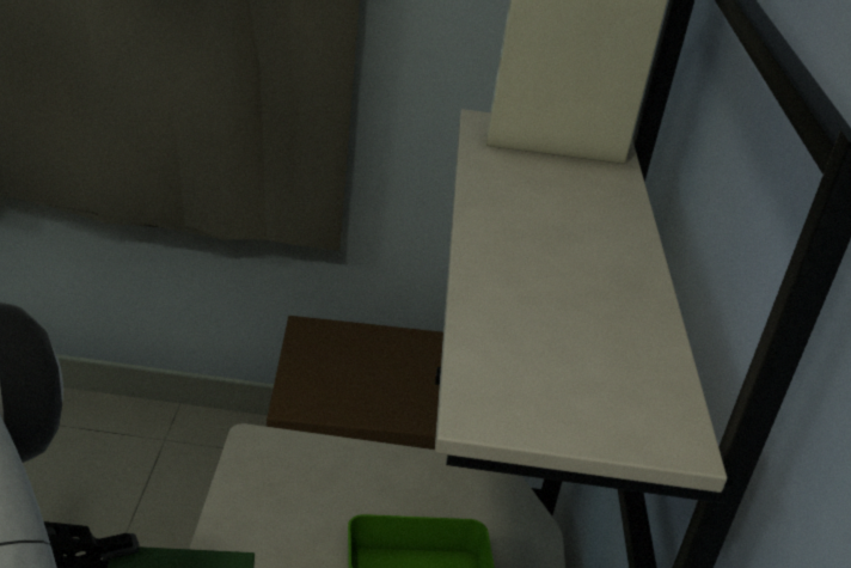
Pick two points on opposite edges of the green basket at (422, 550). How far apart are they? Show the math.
True size ~ 17.8 cm
Edges: (347, 560), (493, 565)
Size in the image = sqrt((493 - 347)**2 + (565 - 560)**2) = 146 px
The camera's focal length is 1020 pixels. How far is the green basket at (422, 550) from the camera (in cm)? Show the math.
Depth = focal length * true size / size in the image = 1020 * 17.8 / 146 = 124.4 cm
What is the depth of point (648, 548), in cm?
88.3
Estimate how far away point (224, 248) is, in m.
2.321
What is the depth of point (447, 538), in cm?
125.5
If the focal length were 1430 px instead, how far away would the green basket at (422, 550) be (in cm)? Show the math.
Depth = focal length * true size / size in the image = 1430 * 17.8 / 146 = 174.3 cm
